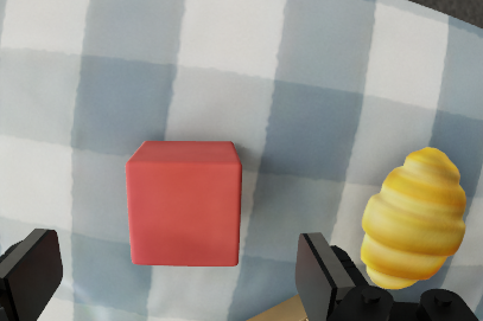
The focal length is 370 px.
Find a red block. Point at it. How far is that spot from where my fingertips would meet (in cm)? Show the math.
Where the fingertips would meet: pixel (176, 250), depth ~ 12.9 cm
Red block: pixel (199, 204), depth ~ 15.6 cm
Ahead = object depth - fingertip depth = 15.6 - 12.9 = 2.7 cm
Right of the fingertips ~ 0.8 cm
Down from the fingertips ~ -1.2 cm
Distance = sqrt(ahead**2 + right**2 + down**2) = sqrt(2.7**2 + 0.8**2 + (-1.2)**2) = 3.1 cm
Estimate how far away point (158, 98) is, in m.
0.20
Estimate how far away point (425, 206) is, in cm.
16.8
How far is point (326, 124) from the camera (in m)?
0.20
